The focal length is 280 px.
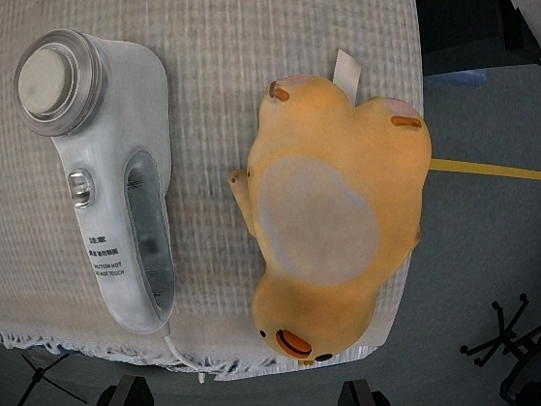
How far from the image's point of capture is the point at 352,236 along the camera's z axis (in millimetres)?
146

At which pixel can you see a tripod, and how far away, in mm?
(38,377), 1005 mm

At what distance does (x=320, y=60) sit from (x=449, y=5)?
10.14 inches

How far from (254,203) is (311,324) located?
9.0cm

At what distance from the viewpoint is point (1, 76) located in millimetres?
162

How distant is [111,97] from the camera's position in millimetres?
118

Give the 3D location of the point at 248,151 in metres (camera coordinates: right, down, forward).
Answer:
(-0.017, -0.039, 0.211)

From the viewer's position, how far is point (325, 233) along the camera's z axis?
0.147 meters

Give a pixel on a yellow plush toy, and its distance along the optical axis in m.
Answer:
[334,234], 0.146 m

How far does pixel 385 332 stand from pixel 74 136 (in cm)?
33.8

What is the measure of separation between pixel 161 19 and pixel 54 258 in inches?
9.45

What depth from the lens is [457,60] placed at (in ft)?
1.130

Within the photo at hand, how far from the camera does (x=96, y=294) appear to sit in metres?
0.235

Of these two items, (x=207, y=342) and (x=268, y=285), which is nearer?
(x=268, y=285)

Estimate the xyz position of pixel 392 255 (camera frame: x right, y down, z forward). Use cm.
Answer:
(7.4, 3.1, 15.8)

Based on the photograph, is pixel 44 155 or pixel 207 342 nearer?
pixel 44 155

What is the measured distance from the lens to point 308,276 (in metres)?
0.162

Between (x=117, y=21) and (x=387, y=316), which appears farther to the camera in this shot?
(x=387, y=316)

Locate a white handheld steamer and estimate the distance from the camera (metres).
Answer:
(129, 242), 0.141 metres

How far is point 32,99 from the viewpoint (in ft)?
0.290
